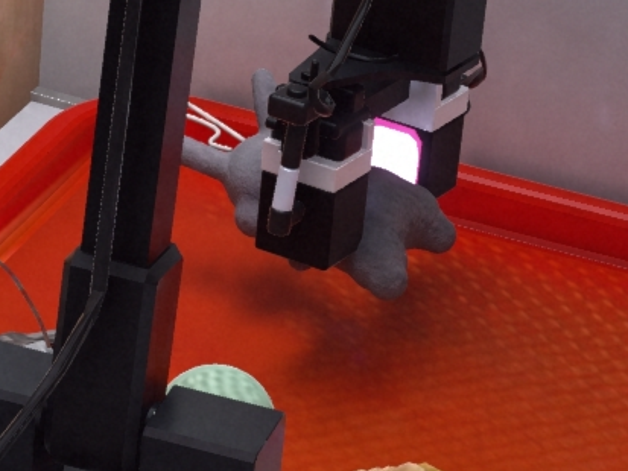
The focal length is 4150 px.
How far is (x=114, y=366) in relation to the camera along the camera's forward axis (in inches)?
45.92

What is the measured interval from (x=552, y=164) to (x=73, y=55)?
0.651 ft

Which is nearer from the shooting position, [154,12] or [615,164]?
[154,12]

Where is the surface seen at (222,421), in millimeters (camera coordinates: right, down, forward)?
(-26, 53, 1176)

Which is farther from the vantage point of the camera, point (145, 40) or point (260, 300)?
point (260, 300)

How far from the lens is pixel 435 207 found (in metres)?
1.465

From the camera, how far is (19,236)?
1.526 metres

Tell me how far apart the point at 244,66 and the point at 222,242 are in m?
0.088

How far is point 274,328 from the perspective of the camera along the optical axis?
1.481 meters

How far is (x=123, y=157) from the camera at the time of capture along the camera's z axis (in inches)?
45.24

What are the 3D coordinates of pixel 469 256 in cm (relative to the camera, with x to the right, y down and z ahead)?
(5.7, 0.8, 153.8)

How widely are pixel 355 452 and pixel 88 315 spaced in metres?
0.277

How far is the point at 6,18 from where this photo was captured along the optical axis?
5.191 feet

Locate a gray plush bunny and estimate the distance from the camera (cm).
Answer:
(379, 274), 143.2 cm

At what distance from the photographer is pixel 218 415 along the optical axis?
1.178 meters

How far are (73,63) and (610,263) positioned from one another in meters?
0.232

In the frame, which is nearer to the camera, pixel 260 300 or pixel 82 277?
pixel 82 277

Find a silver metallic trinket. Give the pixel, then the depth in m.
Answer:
(43, 339), 1.457 m

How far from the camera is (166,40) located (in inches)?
44.63
